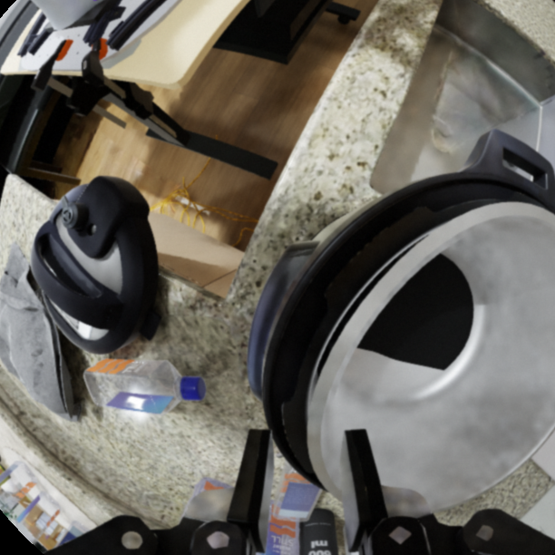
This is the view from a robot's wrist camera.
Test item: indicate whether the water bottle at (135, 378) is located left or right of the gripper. left
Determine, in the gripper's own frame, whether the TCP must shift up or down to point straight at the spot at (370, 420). down
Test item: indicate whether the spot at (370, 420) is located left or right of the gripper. right
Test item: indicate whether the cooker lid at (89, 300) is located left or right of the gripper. left
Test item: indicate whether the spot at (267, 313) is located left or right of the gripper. left
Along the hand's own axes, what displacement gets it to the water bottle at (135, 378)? left: 7.9 in / down: 3.7 in / forward: 6.8 in
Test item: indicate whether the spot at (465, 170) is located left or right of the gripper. right
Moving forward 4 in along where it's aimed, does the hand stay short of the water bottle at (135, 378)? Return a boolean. true
